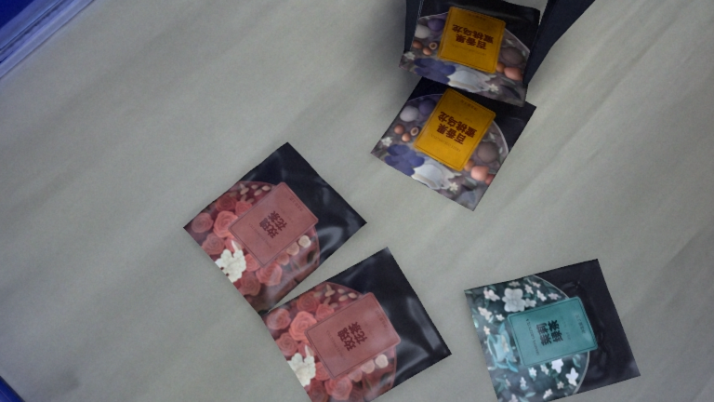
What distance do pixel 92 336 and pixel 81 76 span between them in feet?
0.609

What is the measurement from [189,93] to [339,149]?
4.43 inches

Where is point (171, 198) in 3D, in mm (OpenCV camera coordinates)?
(-123, -2, 653)

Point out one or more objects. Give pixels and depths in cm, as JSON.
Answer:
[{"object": "packet", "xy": [538, 328], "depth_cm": 61.8}]

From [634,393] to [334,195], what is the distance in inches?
8.97

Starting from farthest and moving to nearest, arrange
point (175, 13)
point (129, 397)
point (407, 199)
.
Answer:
point (175, 13), point (407, 199), point (129, 397)

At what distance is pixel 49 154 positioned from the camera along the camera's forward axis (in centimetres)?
66.3

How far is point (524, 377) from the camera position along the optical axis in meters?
0.610

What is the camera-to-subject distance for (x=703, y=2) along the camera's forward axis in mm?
712

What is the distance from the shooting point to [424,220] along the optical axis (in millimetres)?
649

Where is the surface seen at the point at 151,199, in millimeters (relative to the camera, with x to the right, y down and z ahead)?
(-137, -1, 652)

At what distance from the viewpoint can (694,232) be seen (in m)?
0.649

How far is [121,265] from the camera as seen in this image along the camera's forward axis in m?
0.636

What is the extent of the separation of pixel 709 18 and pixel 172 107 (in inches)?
15.29

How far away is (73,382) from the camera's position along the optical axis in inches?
23.95

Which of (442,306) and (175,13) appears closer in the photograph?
(442,306)

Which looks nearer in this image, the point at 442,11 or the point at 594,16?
the point at 442,11

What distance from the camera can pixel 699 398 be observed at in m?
0.609
